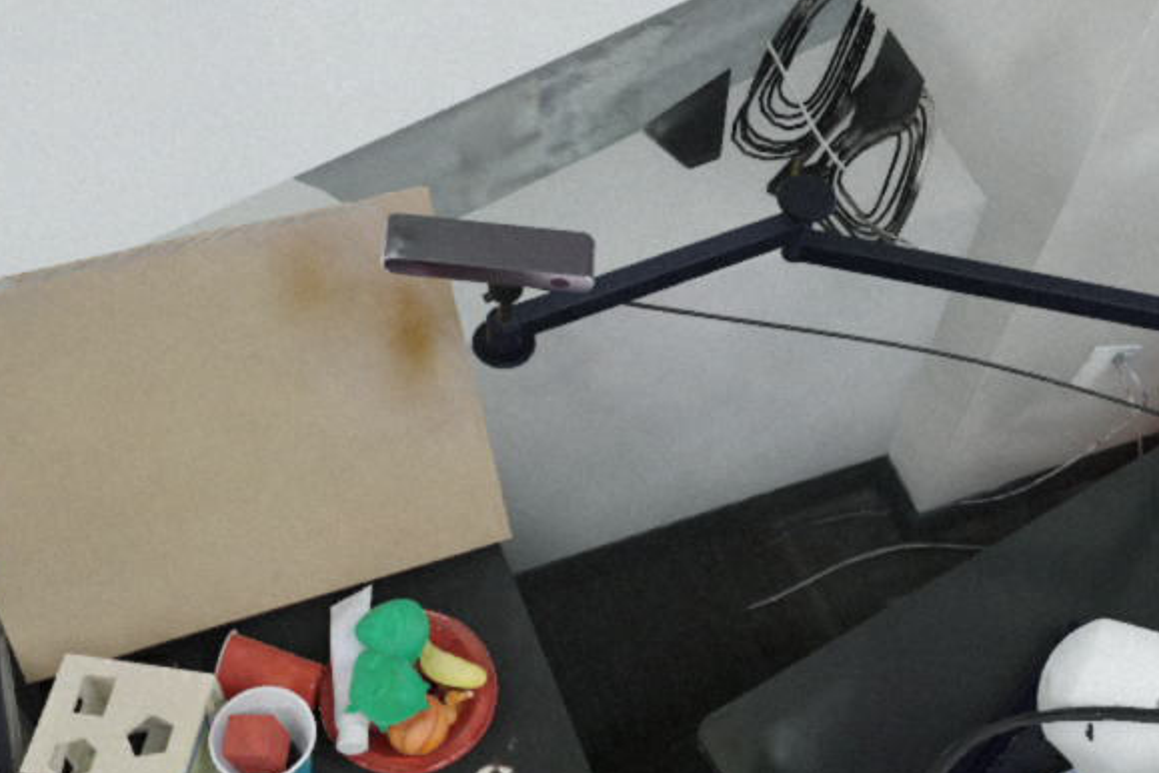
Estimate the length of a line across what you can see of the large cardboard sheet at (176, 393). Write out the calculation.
True size ≈ 40.3 cm
Edge pixels: (141, 246), (232, 622)
Size in pixels = sqrt((232 - 141)^2 + (622 - 246)^2) = 387 px
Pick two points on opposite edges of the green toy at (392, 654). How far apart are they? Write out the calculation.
True size ≈ 13.3 cm
Edge pixels: (383, 732), (399, 599)
Size in pixels = sqrt((399 - 383)^2 + (732 - 599)^2) = 134 px
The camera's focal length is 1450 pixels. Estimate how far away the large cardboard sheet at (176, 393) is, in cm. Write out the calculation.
Depth = focal length * true size / size in pixels = 1450 * 40.3 / 387 = 151.0 cm
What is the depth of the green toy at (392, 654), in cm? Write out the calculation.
Depth = focal length * true size / size in pixels = 1450 * 13.3 / 134 = 143.9 cm
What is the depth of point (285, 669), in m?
1.473
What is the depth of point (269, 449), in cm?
147.6
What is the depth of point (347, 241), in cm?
143.2
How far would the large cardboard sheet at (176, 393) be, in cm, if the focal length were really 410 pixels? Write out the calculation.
Depth = focal length * true size / size in pixels = 410 * 40.3 / 387 = 42.7 cm
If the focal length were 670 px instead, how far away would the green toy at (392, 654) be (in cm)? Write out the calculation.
Depth = focal length * true size / size in pixels = 670 * 13.3 / 134 = 66.5 cm
